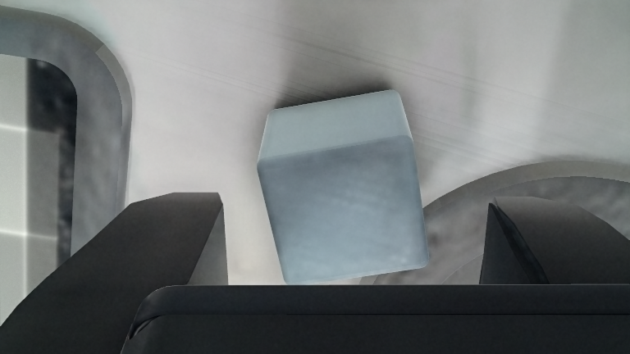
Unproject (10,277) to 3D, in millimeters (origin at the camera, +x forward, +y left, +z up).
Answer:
(139, 60, -20)

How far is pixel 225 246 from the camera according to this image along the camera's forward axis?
3.85 inches

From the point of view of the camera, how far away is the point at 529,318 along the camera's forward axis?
0.032 metres

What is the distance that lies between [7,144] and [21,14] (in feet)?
0.078

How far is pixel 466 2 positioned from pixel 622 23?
0.090 feet

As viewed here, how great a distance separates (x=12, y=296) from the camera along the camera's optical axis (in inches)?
5.54

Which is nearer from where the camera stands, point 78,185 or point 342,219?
point 342,219

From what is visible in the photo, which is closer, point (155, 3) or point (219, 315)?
point (219, 315)

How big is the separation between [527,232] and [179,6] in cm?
6.9

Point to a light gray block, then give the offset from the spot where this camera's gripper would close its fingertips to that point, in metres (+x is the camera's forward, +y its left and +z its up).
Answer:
(322, 188), offset (0.000, 0.004, 0.009)

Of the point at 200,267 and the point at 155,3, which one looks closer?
the point at 200,267

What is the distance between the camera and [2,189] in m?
0.130

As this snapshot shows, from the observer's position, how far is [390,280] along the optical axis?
138 millimetres

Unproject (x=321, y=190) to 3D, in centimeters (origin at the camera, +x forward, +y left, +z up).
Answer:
(10.7, -0.1, -0.2)

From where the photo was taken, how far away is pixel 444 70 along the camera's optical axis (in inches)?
4.88

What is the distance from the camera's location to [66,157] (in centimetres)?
12.7

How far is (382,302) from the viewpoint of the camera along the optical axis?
3.3 cm

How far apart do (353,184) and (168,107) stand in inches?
1.62
